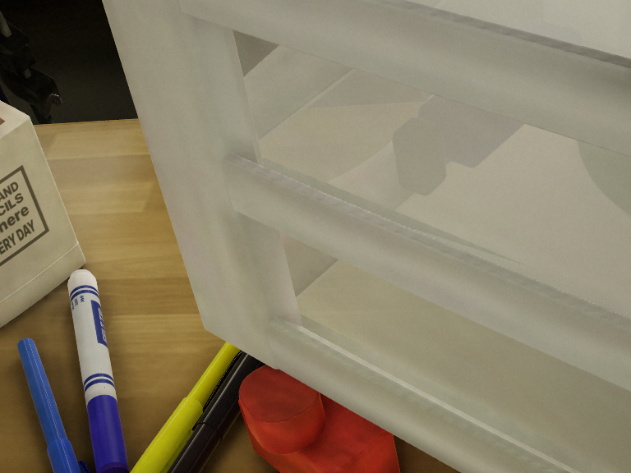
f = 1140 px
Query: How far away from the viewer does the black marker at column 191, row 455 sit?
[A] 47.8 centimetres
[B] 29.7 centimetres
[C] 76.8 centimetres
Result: A
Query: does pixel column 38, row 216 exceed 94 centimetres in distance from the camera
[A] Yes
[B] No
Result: B
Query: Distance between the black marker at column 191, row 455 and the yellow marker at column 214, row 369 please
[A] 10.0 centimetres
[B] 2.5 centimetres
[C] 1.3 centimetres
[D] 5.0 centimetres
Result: D
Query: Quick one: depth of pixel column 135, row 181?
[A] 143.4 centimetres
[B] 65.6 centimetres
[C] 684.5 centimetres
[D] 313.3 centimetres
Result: B
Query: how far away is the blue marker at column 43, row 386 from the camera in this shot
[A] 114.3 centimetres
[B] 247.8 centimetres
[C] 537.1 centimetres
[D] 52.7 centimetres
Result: D
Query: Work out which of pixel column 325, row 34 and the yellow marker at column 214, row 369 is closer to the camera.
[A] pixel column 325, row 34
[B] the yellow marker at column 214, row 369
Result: A
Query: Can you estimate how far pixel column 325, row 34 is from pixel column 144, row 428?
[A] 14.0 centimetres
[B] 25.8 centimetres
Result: B
